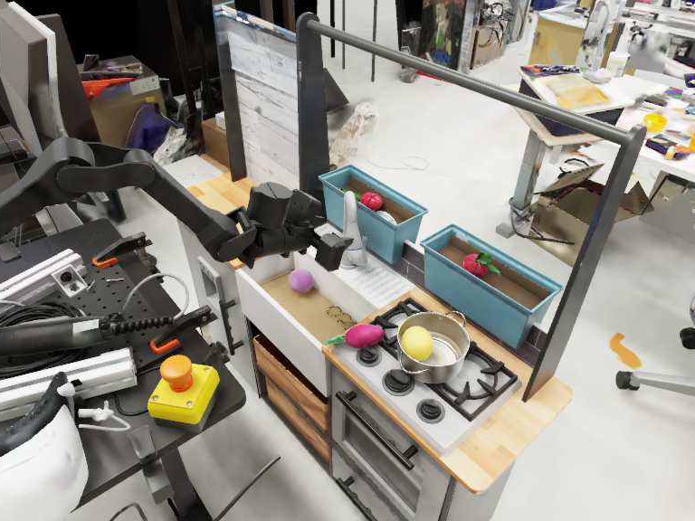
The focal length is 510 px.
Of the silver metal pot @ 444,366 and the stop button @ 189,400, the more distant from the viewpoint is the silver metal pot.
Seen from the camera, the teal planter box @ 479,294 lies at a depth of 950mm.
The distance between the lens and the oven drawer @ 361,497 is 1233mm.
